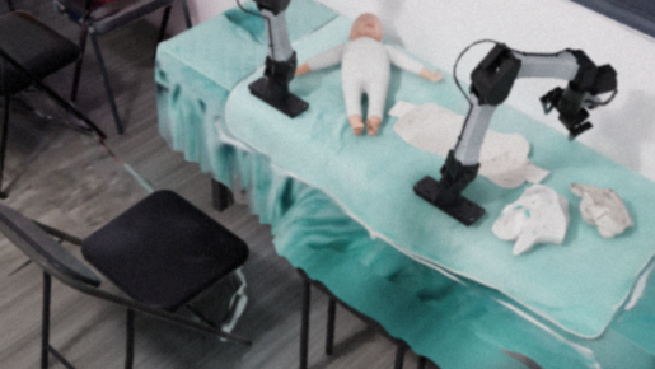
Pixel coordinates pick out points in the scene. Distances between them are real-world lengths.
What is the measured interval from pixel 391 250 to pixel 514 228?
1.124 feet

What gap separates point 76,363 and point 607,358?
1.60m

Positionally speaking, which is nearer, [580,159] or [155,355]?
[580,159]

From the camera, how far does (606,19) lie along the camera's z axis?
8.354ft

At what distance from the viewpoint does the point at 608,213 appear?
2.43 metres

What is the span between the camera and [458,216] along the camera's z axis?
2.45 m

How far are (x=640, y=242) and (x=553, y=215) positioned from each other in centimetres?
24.9

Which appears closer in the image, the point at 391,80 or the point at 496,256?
the point at 496,256

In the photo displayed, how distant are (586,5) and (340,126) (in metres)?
0.77

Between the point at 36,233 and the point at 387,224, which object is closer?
the point at 36,233

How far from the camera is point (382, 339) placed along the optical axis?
302.3 cm

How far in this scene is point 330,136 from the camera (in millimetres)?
2696

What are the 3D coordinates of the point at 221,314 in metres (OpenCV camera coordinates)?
(-0.345, 0.426, 3.071)

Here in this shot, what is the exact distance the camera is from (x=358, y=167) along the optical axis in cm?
260.8

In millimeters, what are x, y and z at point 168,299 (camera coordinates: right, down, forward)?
(-434, 314, 2571)

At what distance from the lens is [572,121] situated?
7.937 ft

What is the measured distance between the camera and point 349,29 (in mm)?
3126
